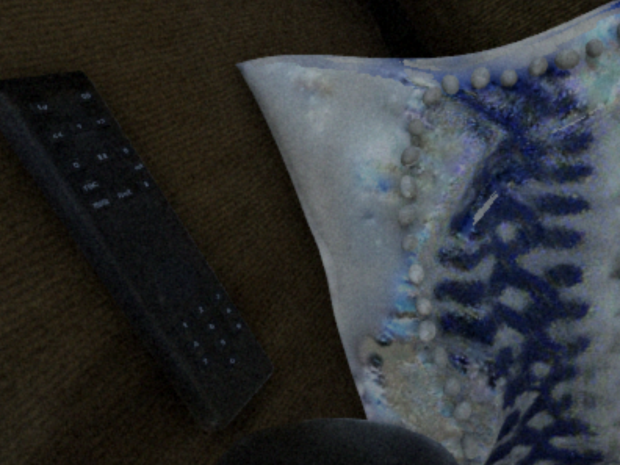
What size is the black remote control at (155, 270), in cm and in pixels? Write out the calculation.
Actual size ~ 17.7 cm
Edges: (26, 77), (245, 405)
Size in pixels = sqrt((245 - 26)**2 + (405 - 77)**2) = 394 px
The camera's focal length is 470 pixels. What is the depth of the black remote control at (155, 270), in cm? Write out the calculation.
Depth = focal length * actual size / size in pixels = 470 * 17.7 / 394 = 21.1 cm
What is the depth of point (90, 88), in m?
0.224
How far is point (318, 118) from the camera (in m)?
0.302
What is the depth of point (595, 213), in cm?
27.2
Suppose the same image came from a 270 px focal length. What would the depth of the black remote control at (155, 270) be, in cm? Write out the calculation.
Depth = focal length * actual size / size in pixels = 270 * 17.7 / 394 = 12.1 cm
